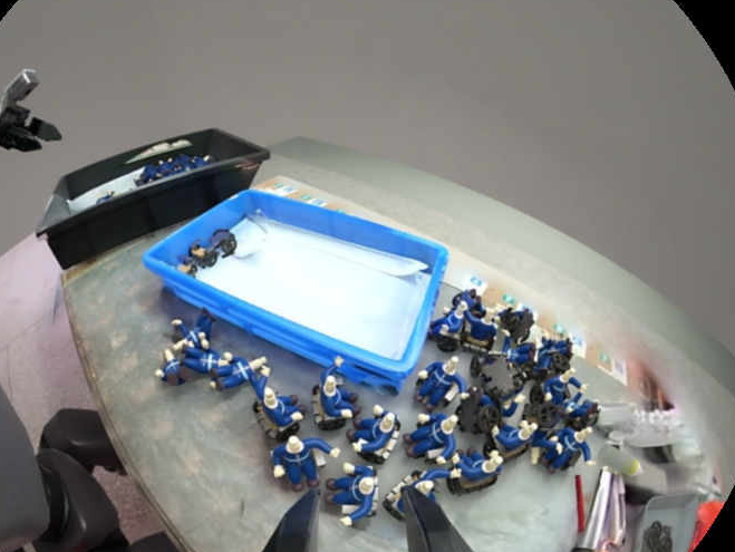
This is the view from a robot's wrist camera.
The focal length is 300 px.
Query: how far is the blue tray seen at (253, 317) from the blue figurine seen at (197, 361) in real life
A) 24 centimeters
B) 14 centimeters
C) 4 centimeters
D) 8 centimeters
Result: D
Query: From the camera's point of view, which is nearer: point (155, 148) or the toy seen at (542, 417)?
A) point (155, 148)
B) the toy seen at (542, 417)
Result: B
Query: Determine the additional camera distance of point (374, 425) over point (427, 503).
A) 16 centimeters
B) 27 centimeters
Result: A
Query: Given point (228, 259) and point (370, 357), return the one farther from the camera.
A) point (370, 357)
B) point (228, 259)
Result: B
